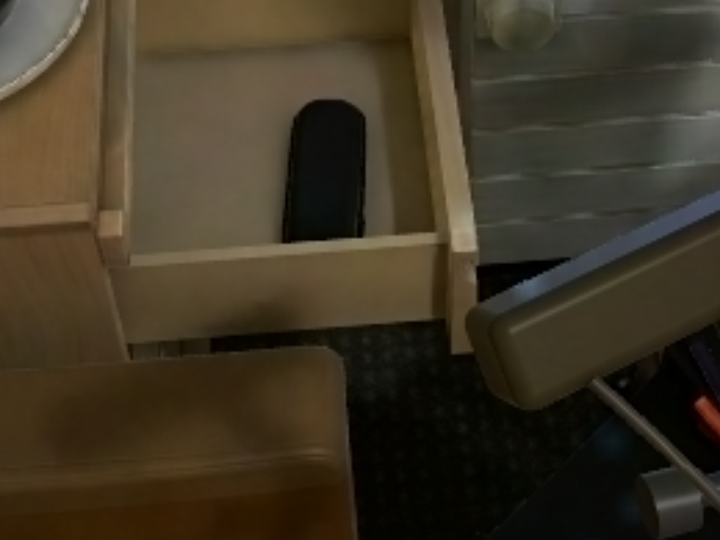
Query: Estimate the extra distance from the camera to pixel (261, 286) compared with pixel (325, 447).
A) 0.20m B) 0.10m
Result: A
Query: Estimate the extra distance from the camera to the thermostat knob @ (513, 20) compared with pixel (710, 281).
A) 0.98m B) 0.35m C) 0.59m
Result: A
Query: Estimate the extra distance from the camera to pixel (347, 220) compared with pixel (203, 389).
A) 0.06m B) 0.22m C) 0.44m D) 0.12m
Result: B
